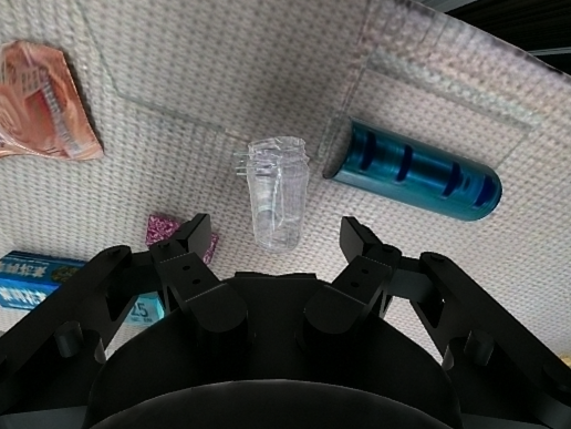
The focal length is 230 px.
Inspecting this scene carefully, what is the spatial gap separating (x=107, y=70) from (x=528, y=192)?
0.47 m

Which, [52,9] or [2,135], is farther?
[2,135]

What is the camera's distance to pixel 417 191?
227 millimetres

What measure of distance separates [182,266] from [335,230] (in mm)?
244

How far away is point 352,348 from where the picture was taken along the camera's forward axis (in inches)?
2.38

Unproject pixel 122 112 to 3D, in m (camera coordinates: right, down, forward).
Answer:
(-0.166, -0.104, 0.211)

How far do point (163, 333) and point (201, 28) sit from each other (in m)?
0.23

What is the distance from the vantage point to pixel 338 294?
6.6 cm

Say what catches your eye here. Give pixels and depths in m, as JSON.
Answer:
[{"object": "clear plastic container", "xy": [273, 163], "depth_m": 0.190}, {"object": "teal half cylinder", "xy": [425, 170], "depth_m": 0.218}]

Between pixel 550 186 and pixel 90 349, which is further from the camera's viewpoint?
pixel 550 186

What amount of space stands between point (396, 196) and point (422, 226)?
3.64 inches

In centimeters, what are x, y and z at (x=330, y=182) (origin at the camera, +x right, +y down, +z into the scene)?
(5.1, -4.0, 26.2)

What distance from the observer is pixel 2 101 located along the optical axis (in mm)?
180

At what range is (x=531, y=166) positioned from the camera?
25.9cm

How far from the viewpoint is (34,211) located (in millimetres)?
272

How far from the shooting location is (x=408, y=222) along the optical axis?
297 millimetres

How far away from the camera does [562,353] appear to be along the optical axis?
1.558ft

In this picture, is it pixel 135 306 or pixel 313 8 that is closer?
pixel 313 8
